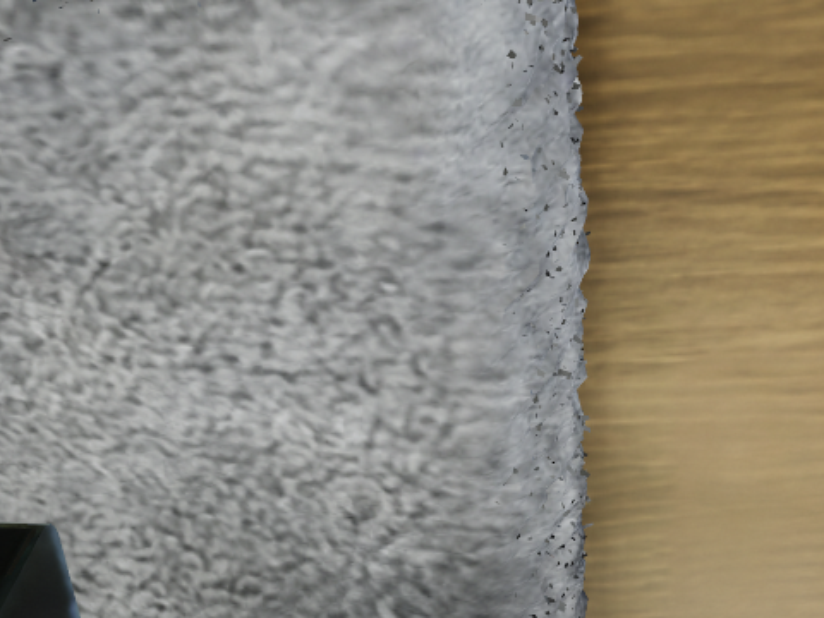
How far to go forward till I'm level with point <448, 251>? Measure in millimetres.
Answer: 13 mm in the pointing direction.
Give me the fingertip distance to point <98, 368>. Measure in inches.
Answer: Approximately 2.0 in.
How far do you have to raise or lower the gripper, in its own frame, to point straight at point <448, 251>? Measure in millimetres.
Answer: It's 26 mm up in the gripper's frame.
